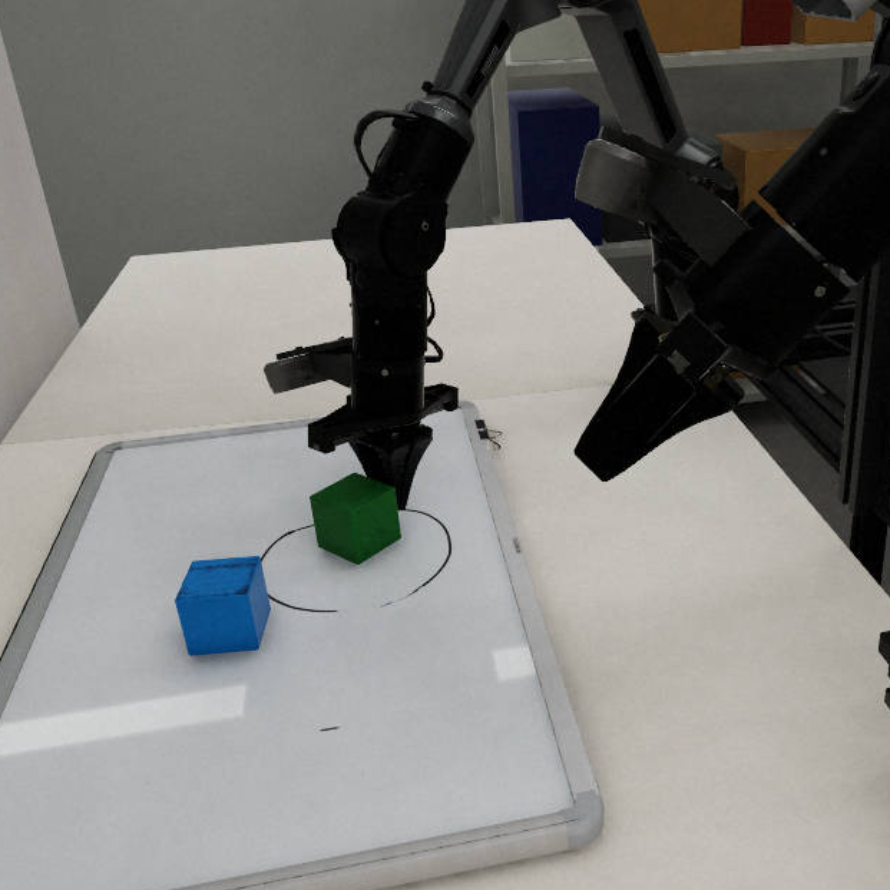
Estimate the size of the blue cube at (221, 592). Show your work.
True span ≈ 6.6 cm
Edges: (218, 558), (227, 653)
Apparent span = √((227 - 218)² + (653 - 558)²) = 95 px
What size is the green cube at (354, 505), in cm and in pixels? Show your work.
True span ≈ 7.2 cm
Edges: (349, 475), (363, 561)
Apparent span = √((363 - 349)² + (561 - 475)²) = 87 px
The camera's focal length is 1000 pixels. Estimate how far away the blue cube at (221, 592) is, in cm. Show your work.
Distance = focal length × true span / apparent span = 1000 × 6.6 / 95 = 69.5 cm
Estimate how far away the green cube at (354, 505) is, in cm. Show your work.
Distance = focal length × true span / apparent span = 1000 × 7.2 / 87 = 82.8 cm
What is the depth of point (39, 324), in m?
1.213
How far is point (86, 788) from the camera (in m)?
0.580
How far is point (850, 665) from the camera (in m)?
0.676
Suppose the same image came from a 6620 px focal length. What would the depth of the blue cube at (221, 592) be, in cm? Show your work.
Distance = focal length × true span / apparent span = 6620 × 6.6 / 95 = 459.9 cm
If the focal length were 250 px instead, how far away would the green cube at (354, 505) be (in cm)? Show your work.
Distance = focal length × true span / apparent span = 250 × 7.2 / 87 = 20.7 cm
